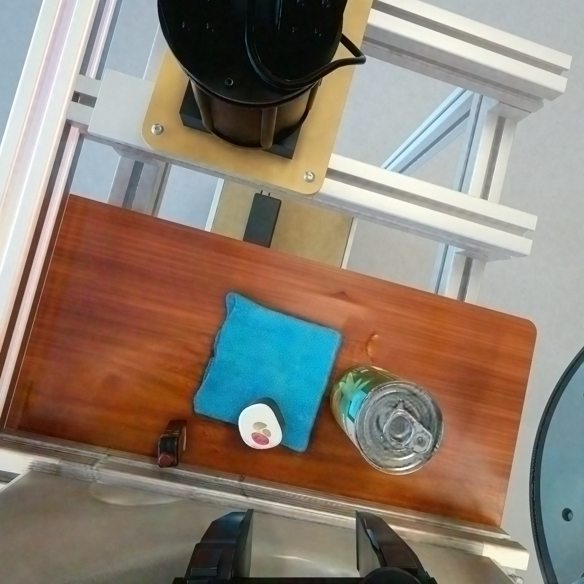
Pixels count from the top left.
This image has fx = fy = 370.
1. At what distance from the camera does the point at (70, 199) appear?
I'd estimate 323 mm.
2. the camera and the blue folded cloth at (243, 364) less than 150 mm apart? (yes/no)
no
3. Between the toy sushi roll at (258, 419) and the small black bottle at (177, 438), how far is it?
Just about 64 mm.
